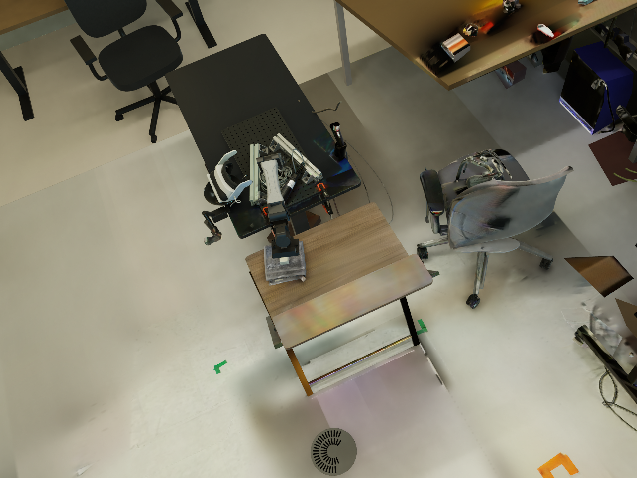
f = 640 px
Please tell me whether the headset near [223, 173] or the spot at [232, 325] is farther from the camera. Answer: spot at [232, 325]
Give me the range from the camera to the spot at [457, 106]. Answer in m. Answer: 4.04
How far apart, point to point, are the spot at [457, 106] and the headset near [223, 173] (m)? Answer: 1.87
